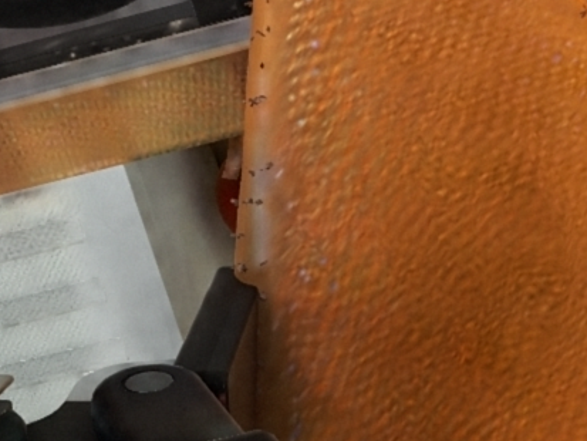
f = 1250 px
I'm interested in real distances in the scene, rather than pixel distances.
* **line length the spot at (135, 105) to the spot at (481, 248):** 19 cm.
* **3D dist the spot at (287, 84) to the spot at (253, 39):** 1 cm.
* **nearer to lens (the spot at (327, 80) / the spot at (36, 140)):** The spot at (327, 80).
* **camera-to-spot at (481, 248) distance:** 16 cm.
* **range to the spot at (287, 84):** 17 cm.
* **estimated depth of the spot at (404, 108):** 16 cm.
